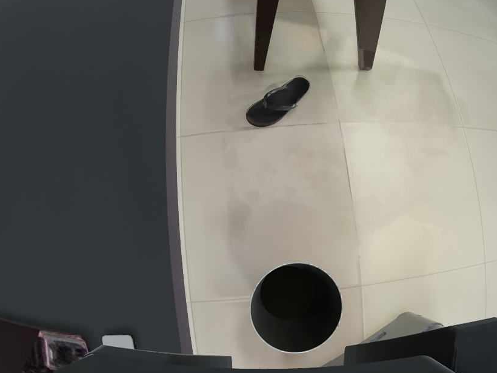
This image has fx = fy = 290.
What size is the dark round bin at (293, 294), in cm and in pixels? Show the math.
True size ≈ 24.4 cm
Opposite edges: (249, 307), (343, 307)
Size in pixels = 343 − 249 = 94 px
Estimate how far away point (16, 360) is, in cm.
16.3
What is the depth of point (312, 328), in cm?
82.2
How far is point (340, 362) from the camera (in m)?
0.85
